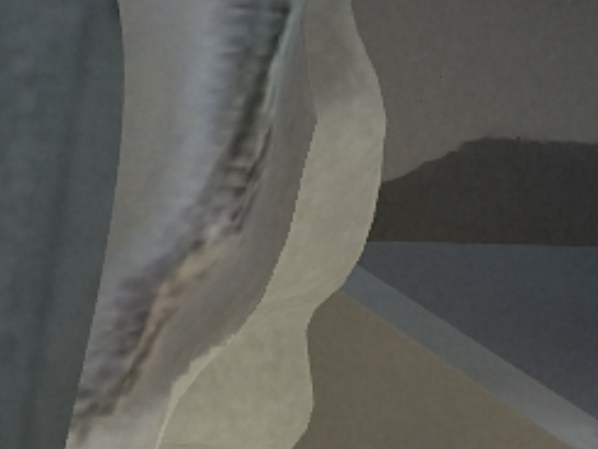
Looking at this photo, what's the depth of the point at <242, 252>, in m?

The depth is 0.19 m.

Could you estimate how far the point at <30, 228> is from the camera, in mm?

158 mm or so.

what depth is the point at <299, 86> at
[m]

It's about 0.19 m away.

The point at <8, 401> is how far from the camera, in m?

About 0.16 m from the camera.

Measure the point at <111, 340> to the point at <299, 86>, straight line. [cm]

4 cm

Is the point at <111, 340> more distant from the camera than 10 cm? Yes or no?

yes

